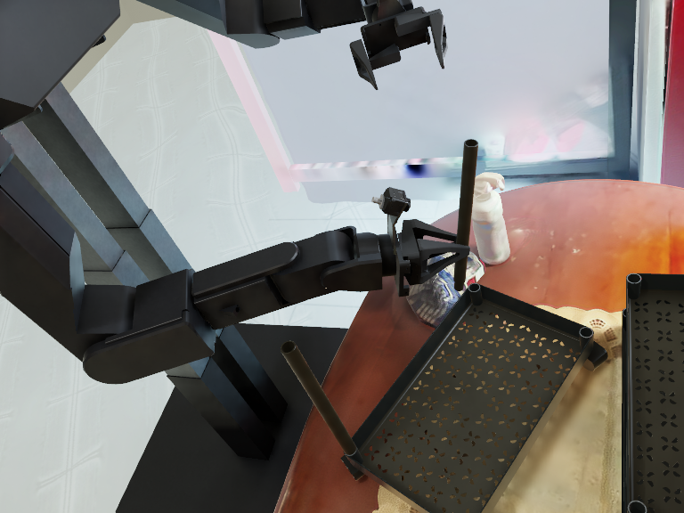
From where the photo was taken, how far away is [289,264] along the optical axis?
804 millimetres

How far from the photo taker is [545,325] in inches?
34.69

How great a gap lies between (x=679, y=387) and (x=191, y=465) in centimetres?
111.6

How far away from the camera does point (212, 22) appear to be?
42.02 inches

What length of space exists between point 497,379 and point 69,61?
0.669 metres

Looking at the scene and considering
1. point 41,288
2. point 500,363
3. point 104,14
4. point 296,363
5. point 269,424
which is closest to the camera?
point 296,363

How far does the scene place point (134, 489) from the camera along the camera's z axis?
148.4 cm

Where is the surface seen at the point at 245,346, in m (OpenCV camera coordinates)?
(-0.206, 0.192, 1.338)

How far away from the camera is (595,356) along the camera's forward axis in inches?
32.79

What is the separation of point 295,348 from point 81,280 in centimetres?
35.4

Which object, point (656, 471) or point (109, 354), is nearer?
point (656, 471)

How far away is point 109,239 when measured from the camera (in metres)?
0.976

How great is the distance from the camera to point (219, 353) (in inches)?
51.06

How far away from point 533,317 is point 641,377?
0.577 ft

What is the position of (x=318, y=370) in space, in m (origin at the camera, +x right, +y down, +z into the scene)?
(-0.059, 0.284, 1.561)

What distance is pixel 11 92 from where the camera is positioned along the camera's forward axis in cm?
66.3

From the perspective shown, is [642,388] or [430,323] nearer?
[642,388]
